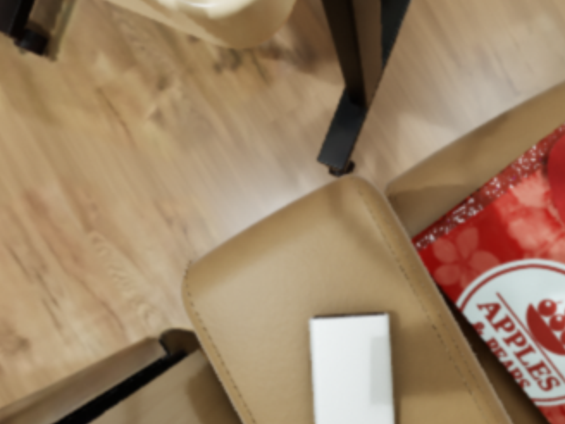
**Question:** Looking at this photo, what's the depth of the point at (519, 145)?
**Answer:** 13.6 inches or so.

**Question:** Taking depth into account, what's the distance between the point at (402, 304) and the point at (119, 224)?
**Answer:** Close to 36.3 inches.

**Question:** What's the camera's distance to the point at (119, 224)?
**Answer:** Looks like 38.8 inches.

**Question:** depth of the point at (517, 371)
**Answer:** The depth is 12.5 inches.

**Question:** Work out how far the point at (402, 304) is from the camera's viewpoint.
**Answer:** That's 5.8 inches.

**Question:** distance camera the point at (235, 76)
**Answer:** Roughly 36.0 inches from the viewpoint.

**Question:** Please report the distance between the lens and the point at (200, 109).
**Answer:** Around 36.8 inches.

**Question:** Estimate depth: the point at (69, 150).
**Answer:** Its depth is about 40.2 inches.

